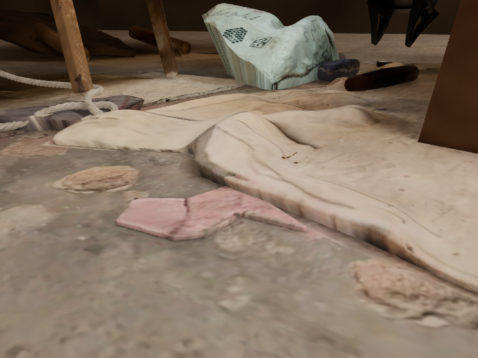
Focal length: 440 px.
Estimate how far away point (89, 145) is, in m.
0.527
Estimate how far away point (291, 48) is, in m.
0.912
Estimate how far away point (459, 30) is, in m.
0.431
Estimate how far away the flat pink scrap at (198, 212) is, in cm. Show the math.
Physical size ≈ 12.6 cm
Edge pixels: (117, 219), (277, 207)
Size in the image = √((277 - 117)² + (219 - 207)²) = 160 px
Depth = focal length × physical size / size in the image = 440 × 12.6 / 160 = 34.6 cm
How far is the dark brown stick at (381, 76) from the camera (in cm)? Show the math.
Physical size ≈ 3.6 cm
Edge pixels: (380, 69), (383, 87)
Size in the image = √((383 - 380)² + (87 - 69)²) = 18 px
Depth = focal length × physical size / size in the image = 440 × 3.6 / 18 = 88.0 cm
